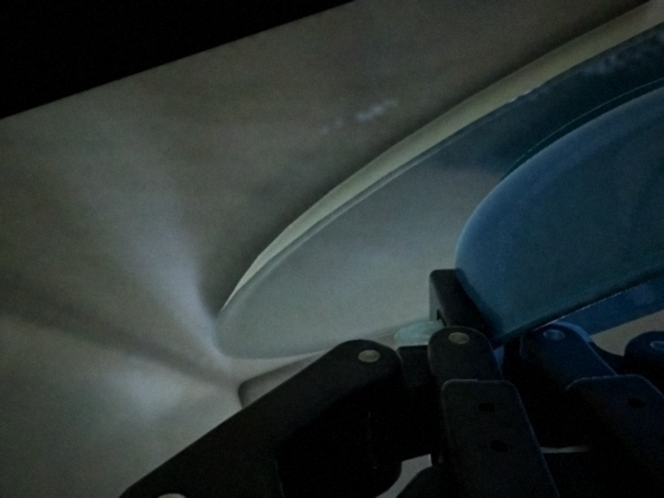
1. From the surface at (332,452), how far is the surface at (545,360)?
1.8 in
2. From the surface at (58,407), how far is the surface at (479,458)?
4.1 in
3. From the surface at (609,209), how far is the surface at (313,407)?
2.5 in
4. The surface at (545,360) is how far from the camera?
4.5 in
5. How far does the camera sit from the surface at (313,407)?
4.1 in
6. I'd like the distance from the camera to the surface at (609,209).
4.6 in
